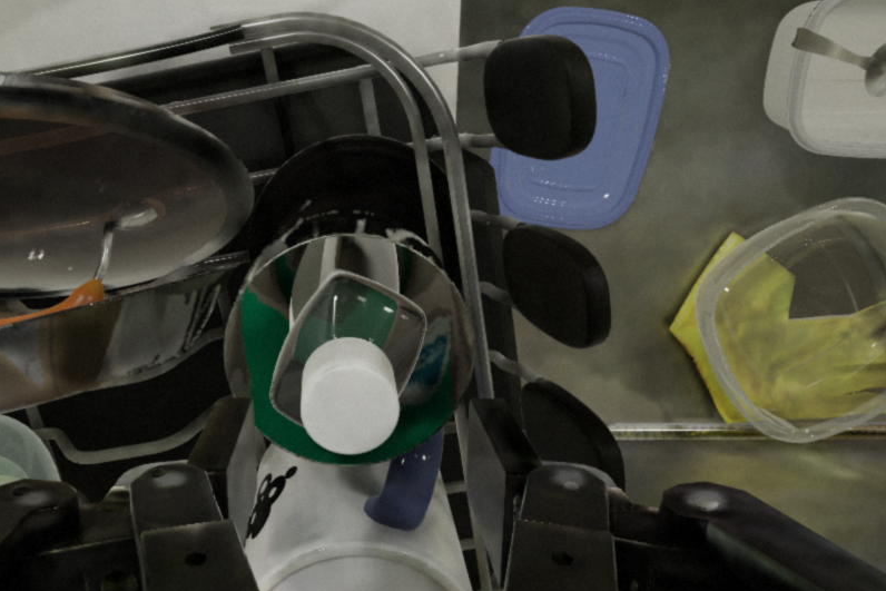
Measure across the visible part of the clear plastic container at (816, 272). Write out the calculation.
True size ~ 17.7 cm
Edge pixels: (799, 212), (799, 442)
Apparent size = 442 - 212 = 230 px
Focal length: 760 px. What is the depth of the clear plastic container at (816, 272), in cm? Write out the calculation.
Distance from the camera = focal length * true size / apparent size = 760 * 17.7 / 230 = 58.5 cm
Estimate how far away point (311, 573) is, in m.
0.240
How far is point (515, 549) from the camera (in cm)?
9.0
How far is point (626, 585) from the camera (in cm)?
11.4
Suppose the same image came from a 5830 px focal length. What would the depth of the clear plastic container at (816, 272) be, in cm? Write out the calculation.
Distance from the camera = focal length * true size / apparent size = 5830 * 17.7 / 230 = 448.7 cm
